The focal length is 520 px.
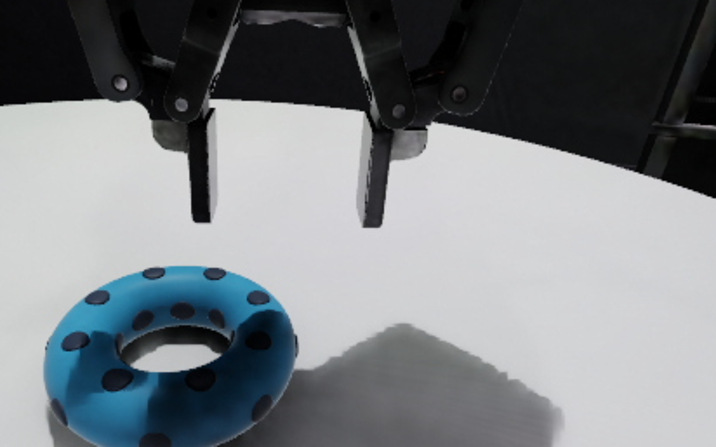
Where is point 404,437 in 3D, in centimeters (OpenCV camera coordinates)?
(1.5, 7.8, 19.8)

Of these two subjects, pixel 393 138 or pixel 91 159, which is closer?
pixel 393 138

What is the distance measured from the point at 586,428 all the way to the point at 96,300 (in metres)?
0.198

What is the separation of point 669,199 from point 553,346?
10.35 inches

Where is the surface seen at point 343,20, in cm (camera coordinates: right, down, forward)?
(-0.5, -6.1, 15.6)

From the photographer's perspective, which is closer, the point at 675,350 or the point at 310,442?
the point at 310,442

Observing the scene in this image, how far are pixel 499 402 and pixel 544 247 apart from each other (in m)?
0.155

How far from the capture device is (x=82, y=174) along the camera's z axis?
0.382m

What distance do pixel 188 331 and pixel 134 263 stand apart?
7.0 centimetres

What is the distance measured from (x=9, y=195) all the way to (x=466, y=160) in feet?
1.242

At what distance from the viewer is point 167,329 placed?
0.767ft

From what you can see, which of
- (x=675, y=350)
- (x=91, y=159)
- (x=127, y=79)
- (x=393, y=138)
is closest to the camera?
(x=127, y=79)

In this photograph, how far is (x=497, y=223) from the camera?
1.241 feet

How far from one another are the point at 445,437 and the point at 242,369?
3.16 inches

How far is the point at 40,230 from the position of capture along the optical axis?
11.81 inches

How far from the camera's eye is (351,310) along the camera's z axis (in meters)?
0.265

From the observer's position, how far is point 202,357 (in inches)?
8.69

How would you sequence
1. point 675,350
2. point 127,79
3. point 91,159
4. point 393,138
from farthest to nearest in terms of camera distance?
point 91,159 > point 675,350 > point 393,138 > point 127,79

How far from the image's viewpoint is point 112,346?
0.619 feet

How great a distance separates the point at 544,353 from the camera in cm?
25.3

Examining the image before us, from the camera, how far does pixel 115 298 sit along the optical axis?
0.675ft

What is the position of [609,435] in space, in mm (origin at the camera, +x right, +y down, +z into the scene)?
(93, 80, 213)
